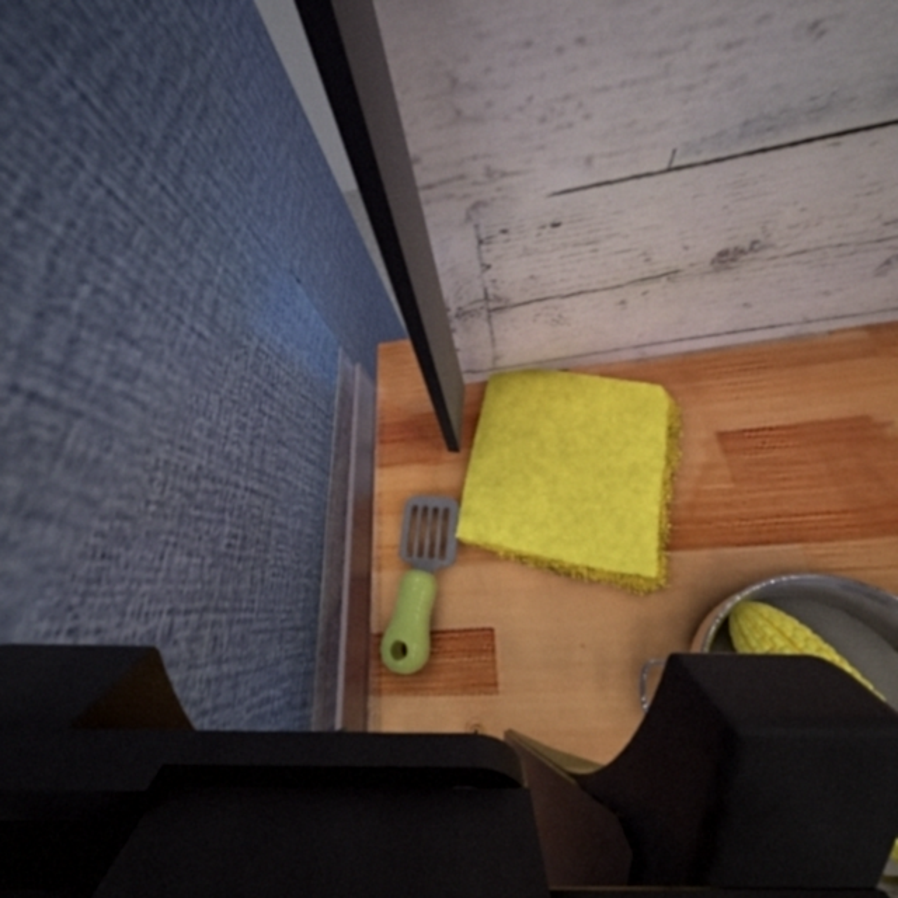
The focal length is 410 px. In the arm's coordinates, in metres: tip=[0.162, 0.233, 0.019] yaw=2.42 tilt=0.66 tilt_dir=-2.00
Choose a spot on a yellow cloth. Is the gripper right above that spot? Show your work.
Yellow cloth: pixel (529, 459)
Where the gripper would land: (461, 699)
Gap right in the image ≈ 0.039 m
Gap up in the image ≈ 0.119 m
Image right, in the arm's axes = (cos(yaw), sin(yaw)) = (cos(2.42), sin(2.42)) = (-0.751, 0.661)
Image up, in the arm's axes = (-sin(yaw), cos(yaw)) = (-0.661, -0.751)
Move = gap right * image right + gap up * image up = 0.039 * (-0.751, 0.661) + 0.119 * (-0.661, -0.751) = (-0.108, -0.064) m
Target = tip + move = (0.162, 0.233) + (-0.108, -0.064) = (0.054, 0.169) m
Length of the move = sqrt((-0.108)^2 + (-0.064)^2) = 0.126 m
Lined up (within 0.02 m)? 0.126 >= 0.02, so no
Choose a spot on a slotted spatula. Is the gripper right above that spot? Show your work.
Slotted spatula: pixel (406, 612)
Where the gripper would land: (461, 699)
Gap right in the image ≈ -0.025 m
Gap up in the image ≈ 0.039 m
Image right, in the arm's axes = (cos(yaw), sin(yaw)) = (cos(2.42), sin(2.42)) = (-0.751, 0.661)
Image up, in the arm's axes = (-sin(yaw), cos(yaw)) = (-0.661, -0.751)
Move = gap right * image right + gap up * image up = -0.025 * (-0.751, 0.661) + 0.039 * (-0.661, -0.751) = (-0.007, -0.046) m
Target = tip + move = (0.162, 0.233) + (-0.007, -0.046) = (0.155, 0.187) m
Length of the move = sqrt((-0.007)^2 + (-0.046)^2) = 0.047 m
Lined up (within 0.02 m)? 0.047 >= 0.02, so no
